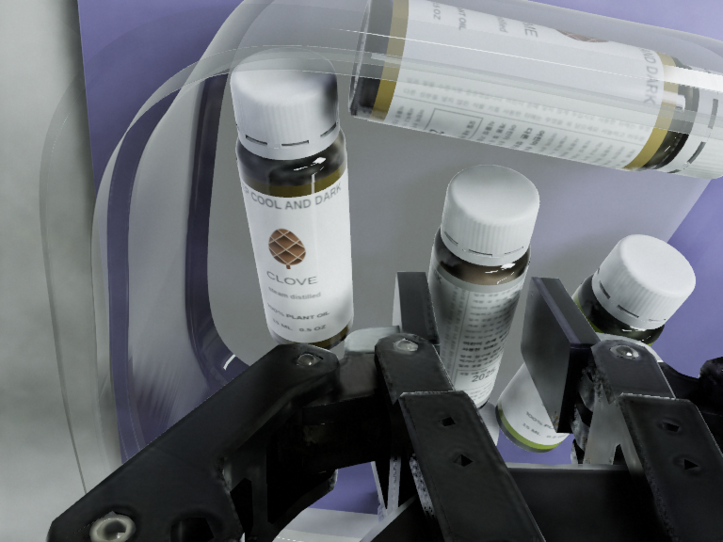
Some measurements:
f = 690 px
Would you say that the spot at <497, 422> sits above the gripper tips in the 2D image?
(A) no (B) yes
(A) no

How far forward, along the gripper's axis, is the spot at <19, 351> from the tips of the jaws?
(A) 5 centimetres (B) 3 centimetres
(A) 5 centimetres

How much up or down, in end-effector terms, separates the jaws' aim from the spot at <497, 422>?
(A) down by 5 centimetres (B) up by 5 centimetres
(A) down by 5 centimetres

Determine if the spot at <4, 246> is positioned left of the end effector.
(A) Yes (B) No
(A) Yes

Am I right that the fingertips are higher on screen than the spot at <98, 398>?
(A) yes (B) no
(A) yes

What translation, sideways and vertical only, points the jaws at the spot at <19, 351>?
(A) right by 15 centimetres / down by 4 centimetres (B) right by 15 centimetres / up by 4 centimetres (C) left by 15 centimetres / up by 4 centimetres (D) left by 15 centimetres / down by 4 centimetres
(D) left by 15 centimetres / down by 4 centimetres

